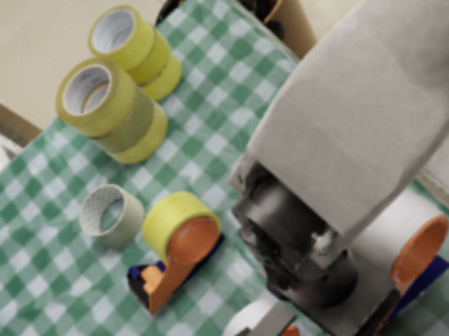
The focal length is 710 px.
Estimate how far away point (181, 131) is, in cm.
110.1
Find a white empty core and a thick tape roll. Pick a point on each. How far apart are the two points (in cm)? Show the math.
White empty core: pixel (137, 215), depth ≈ 104.7 cm
Thick tape roll: pixel (71, 110), depth ≈ 105.5 cm
Offset in the image plane ≈ 18.4 cm
Depth offset = 105.5 - 104.7 = 0.8 cm
Straight-line distance = √(offset in the image plane² + depth offset²) = √(18.4² + 0.8²) = 18.4 cm
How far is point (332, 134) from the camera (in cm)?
40.0
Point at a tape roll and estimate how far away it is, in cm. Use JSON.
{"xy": [96, 46], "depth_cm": 108.0}
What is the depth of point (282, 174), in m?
0.441
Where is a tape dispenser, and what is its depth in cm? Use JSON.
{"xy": [407, 273], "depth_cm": 67.7}
